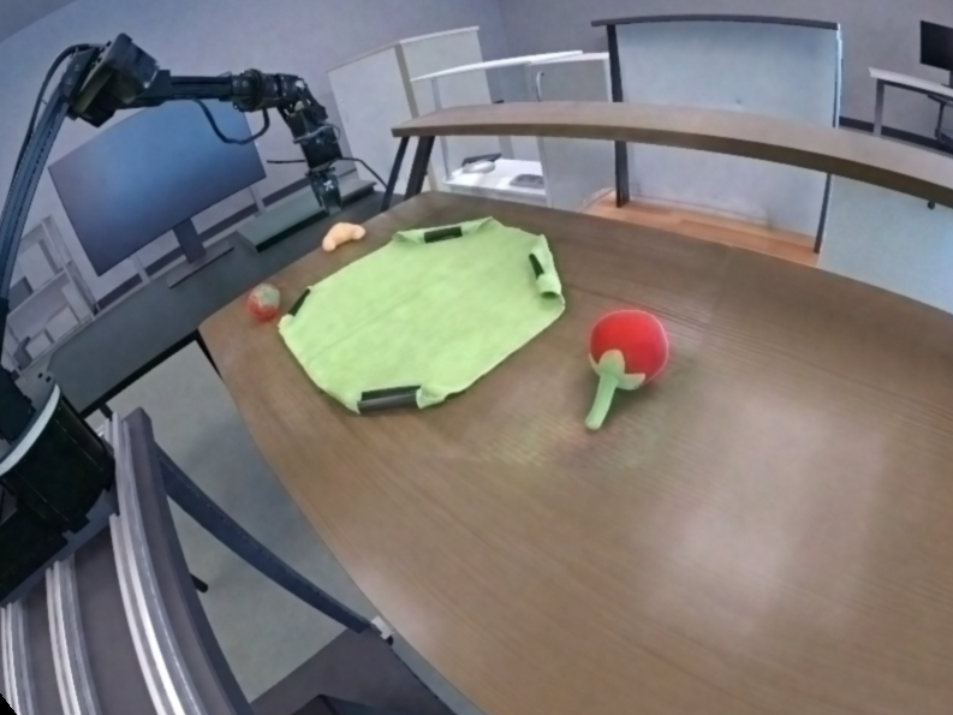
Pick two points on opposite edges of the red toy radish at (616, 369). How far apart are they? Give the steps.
Real span ≈ 4.3 cm
Edge pixels: (593, 368), (659, 371)
Span in the image = √((659 − 593)² + (371 − 368)²) = 66 px
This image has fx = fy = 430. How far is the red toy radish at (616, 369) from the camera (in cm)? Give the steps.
Depth = focal length × real span / span in the image = 430 × 4.3 / 66 = 28.0 cm
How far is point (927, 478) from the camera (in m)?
0.161
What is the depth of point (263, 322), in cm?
46.0
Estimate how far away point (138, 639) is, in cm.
12.7
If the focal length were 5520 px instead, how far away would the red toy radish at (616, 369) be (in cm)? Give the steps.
Depth = focal length × real span / span in the image = 5520 × 4.3 / 66 = 359.6 cm
